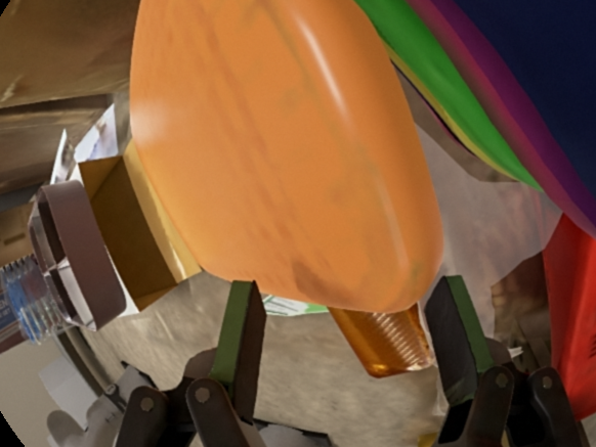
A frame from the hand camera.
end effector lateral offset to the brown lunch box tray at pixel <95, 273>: 11 inches left
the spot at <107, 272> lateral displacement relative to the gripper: 11 inches left
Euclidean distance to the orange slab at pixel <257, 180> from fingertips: 2 inches
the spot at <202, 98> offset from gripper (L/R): 2 inches left
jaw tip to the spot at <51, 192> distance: 14 inches
